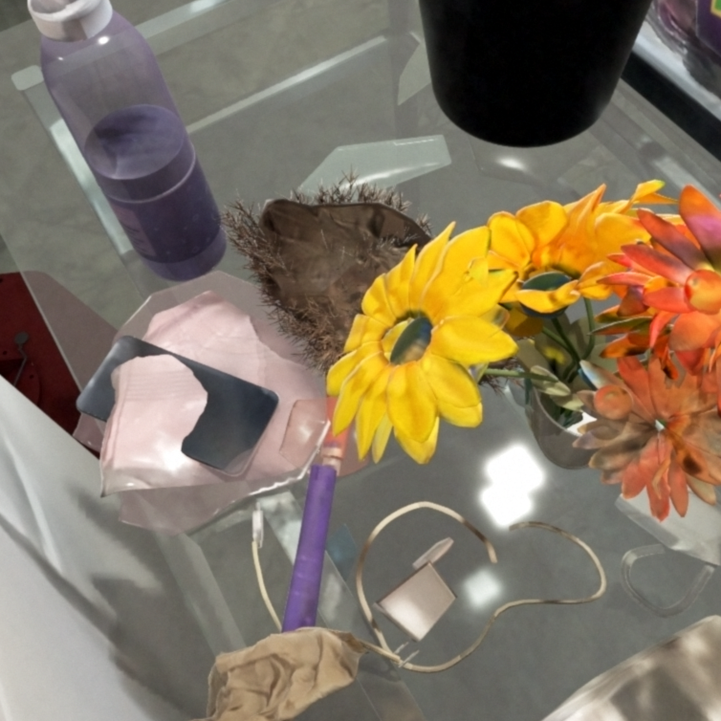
Next: the charger seen at column 424, row 597 or the spot at pixel column 636, row 392, which is closer to the camera?
Answer: The spot at pixel column 636, row 392
Work out how far the beige curved box seen at column 708, row 719 is from the camera's viewpoint.
Answer: 426 millimetres
Let me know the depth of the purple cleaner bottle seen at column 105, row 125.
Answer: 493 millimetres
How much more remote from the camera is the brown rag seen at column 306, row 661 than the spot at pixel column 454, row 321?
Answer: 106 millimetres
Can you tell if the spot at pixel column 407, row 259 is closer to the camera than the spot at pixel column 410, row 626?
Answer: Yes
Okay, the spot at pixel column 322, row 540 versus the spot at pixel column 667, row 674: which one's closer to the camera?
Answer: The spot at pixel column 667, row 674
